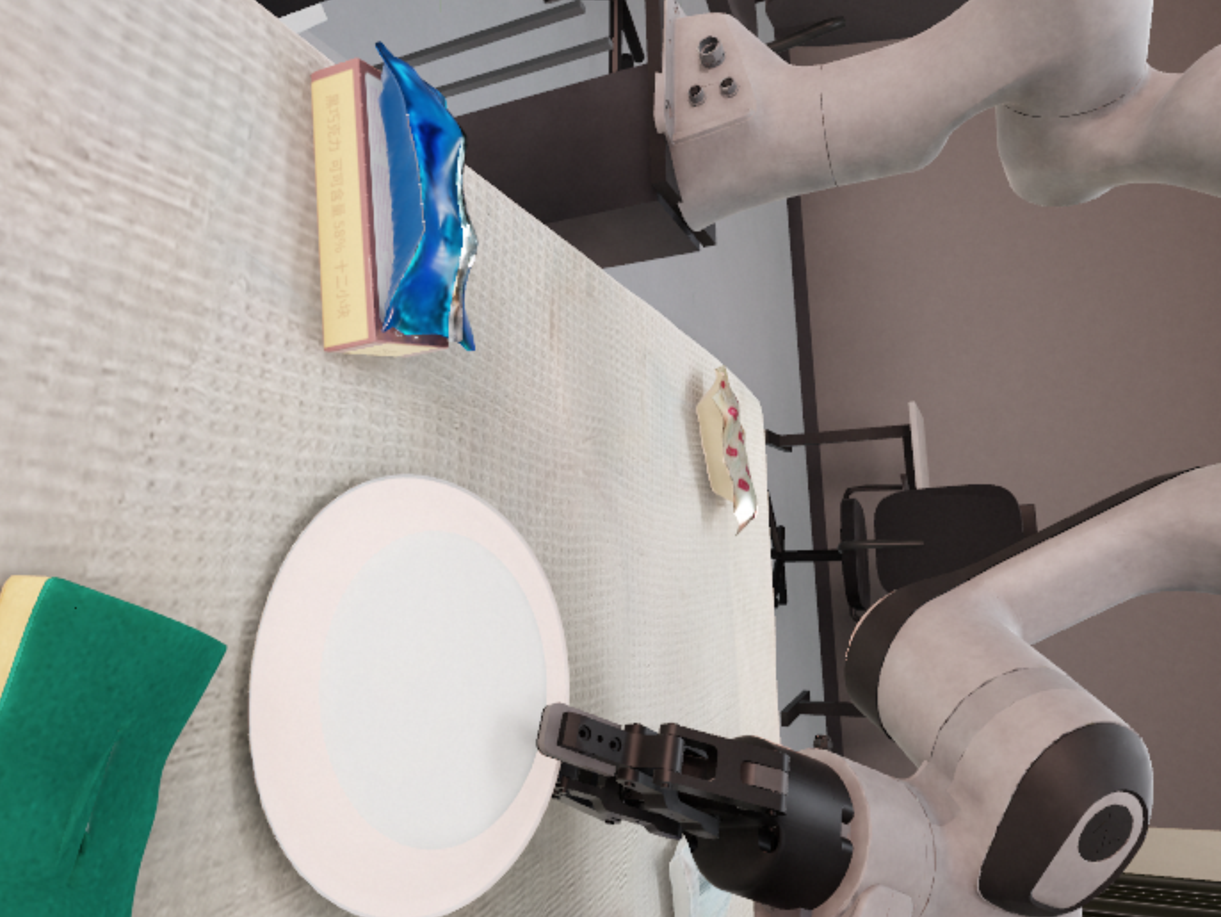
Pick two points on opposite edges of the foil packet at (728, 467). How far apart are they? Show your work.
Actual size ≈ 14.2 cm
Edge pixels: (712, 384), (741, 530)
Size in pixels = √((741 - 712)² + (530 - 384)²) = 149 px
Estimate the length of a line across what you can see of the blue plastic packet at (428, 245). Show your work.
Actual size ≈ 10.5 cm
Edge pixels: (425, 82), (430, 334)
Size in pixels = √((430 - 425)² + (334 - 82)²) = 252 px
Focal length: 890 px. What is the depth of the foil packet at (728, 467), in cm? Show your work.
Distance = focal length · actual size / size in pixels = 890 · 14.2 / 149 = 84.8 cm
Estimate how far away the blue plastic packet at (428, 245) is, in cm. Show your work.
Distance = focal length · actual size / size in pixels = 890 · 10.5 / 252 = 37.1 cm
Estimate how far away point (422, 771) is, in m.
0.350
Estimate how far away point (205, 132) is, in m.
0.322
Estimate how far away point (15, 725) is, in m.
0.216
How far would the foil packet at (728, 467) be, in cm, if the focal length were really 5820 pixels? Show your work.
Distance = focal length · actual size / size in pixels = 5820 · 14.2 / 149 = 554.7 cm
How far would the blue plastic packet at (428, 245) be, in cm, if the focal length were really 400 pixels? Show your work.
Distance = focal length · actual size / size in pixels = 400 · 10.5 / 252 = 16.7 cm
